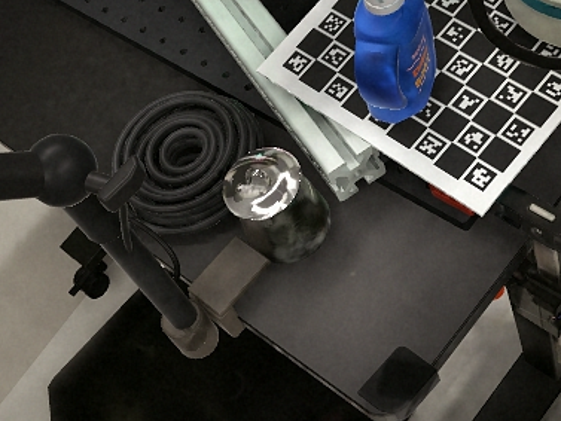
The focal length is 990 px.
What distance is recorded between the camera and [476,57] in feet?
2.249

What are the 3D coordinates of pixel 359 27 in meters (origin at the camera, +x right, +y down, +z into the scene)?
(0.047, -0.110, 0.598)

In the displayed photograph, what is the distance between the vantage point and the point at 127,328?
5.145ft

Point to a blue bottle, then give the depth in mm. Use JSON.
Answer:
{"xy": [404, 90], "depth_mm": 639}

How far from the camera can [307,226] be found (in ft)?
2.249

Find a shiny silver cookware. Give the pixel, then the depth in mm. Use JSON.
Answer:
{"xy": [250, 195], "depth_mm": 664}

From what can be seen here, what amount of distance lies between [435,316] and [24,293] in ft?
3.958

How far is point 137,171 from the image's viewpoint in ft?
1.684

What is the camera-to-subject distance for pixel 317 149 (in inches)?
27.12

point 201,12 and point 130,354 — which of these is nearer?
point 201,12

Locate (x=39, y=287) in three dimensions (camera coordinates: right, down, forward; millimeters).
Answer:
(-425, 136, 1728)

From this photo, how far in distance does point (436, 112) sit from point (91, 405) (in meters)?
0.990

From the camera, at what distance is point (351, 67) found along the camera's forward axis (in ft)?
2.314

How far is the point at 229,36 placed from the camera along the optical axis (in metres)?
0.763

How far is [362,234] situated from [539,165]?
0.132 meters

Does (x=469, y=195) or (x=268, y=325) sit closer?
(x=469, y=195)

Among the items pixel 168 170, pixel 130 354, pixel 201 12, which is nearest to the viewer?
pixel 168 170

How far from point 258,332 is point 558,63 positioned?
0.385 meters

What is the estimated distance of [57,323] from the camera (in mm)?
1682
